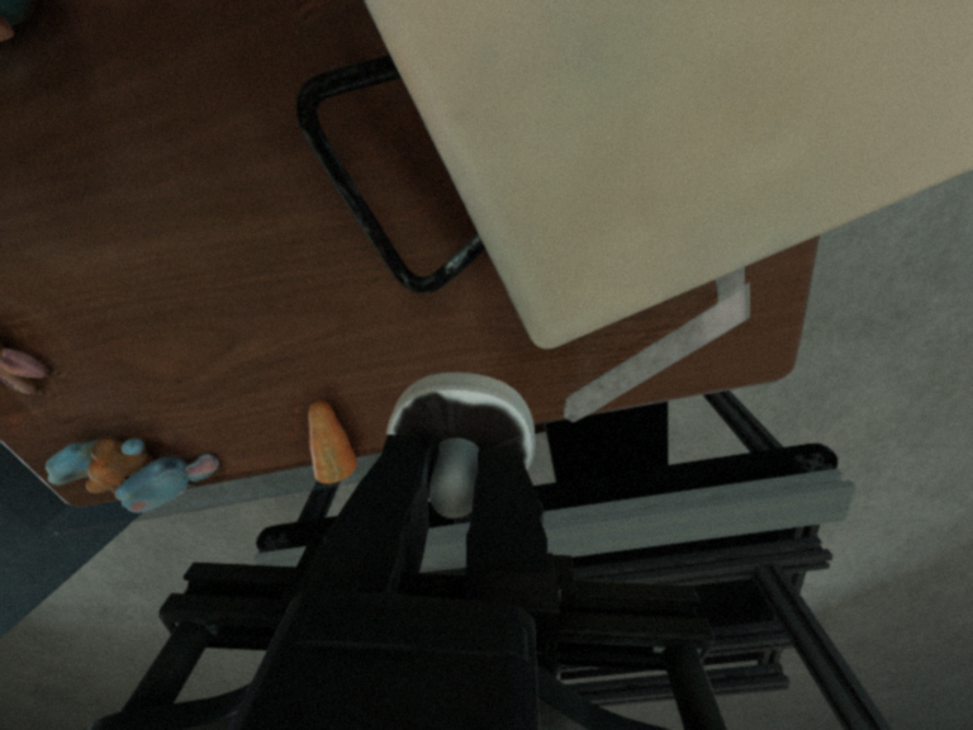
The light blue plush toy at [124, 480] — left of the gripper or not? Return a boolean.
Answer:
true
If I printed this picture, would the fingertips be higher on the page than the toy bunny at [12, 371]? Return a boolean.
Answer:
false
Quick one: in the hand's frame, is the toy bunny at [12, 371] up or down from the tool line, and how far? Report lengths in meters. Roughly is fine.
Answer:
down 0.05 meters
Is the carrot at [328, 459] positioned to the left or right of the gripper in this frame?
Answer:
left
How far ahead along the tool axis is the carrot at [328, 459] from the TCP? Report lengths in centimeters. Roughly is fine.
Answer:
13 centimeters
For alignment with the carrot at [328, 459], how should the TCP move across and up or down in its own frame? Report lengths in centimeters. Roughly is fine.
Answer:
left 10 centimeters, then down 12 centimeters
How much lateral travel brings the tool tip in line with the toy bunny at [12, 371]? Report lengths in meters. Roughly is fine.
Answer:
left 0.30 meters
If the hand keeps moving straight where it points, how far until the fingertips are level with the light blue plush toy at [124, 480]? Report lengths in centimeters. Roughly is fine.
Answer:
12 centimeters
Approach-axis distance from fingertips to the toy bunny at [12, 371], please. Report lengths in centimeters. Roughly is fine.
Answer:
14 centimeters
